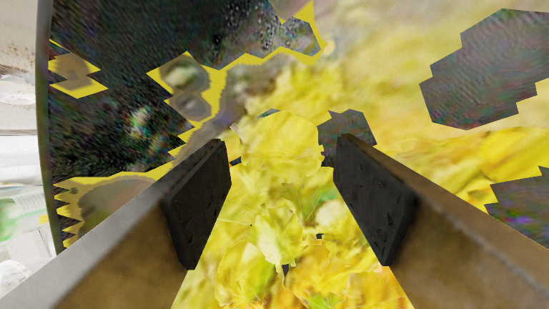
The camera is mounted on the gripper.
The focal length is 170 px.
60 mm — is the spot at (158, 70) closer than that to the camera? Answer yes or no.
no
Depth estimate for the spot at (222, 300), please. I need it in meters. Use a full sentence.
The camera sees the spot at (222, 300) at a depth of 0.118 m.
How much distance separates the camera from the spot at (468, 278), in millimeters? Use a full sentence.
The spot at (468, 278) is at a depth of 26 mm.
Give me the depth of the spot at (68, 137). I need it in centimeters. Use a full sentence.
Looking through the camera, the spot at (68, 137) is about 8.3 cm away.
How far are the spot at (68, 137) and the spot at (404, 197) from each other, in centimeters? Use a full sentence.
The Euclidean distance from the spot at (68, 137) to the spot at (404, 197) measures 13.9 cm.
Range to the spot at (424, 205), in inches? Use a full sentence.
Relative to the camera, the spot at (424, 205) sits at a depth of 1.3 in.
